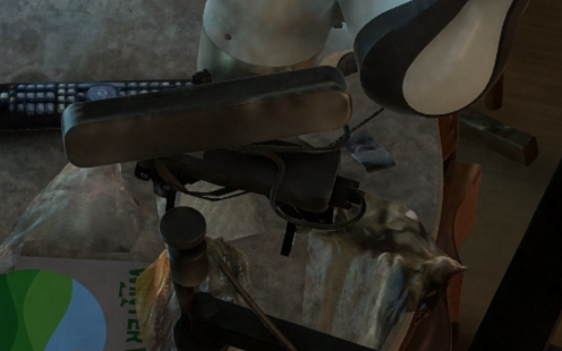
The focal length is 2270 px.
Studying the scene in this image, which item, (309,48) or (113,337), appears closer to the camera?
(309,48)

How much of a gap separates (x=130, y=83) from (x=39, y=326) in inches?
9.86

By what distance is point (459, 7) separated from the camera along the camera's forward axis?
1450mm

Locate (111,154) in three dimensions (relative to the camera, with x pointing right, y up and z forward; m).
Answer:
(-0.101, 0.012, 1.351)

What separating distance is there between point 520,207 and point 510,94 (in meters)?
0.164

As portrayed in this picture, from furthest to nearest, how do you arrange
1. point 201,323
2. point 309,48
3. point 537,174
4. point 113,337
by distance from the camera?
1. point 537,174
2. point 113,337
3. point 309,48
4. point 201,323

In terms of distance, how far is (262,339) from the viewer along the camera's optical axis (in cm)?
139.5

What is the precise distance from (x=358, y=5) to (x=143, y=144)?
8.82 inches

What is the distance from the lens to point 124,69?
2009mm

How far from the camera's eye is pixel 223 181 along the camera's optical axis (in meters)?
1.559

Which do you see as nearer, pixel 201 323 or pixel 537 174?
pixel 201 323

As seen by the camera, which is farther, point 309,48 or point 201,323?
point 309,48

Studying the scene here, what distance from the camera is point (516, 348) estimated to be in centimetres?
234.3

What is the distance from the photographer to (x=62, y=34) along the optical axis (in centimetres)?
203.4

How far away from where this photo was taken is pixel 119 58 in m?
2.017

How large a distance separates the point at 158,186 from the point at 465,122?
909 mm

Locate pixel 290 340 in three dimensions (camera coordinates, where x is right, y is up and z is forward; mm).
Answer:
(6, -101, 1394)

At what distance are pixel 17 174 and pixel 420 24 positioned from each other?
587mm

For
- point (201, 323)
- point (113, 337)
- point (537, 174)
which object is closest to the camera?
point (201, 323)

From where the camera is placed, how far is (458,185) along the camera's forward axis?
2108mm

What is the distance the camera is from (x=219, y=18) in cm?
155.1

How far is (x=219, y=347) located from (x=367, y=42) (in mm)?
224

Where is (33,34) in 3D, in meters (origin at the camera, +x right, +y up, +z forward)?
(-0.222, 0.126, 2.034)
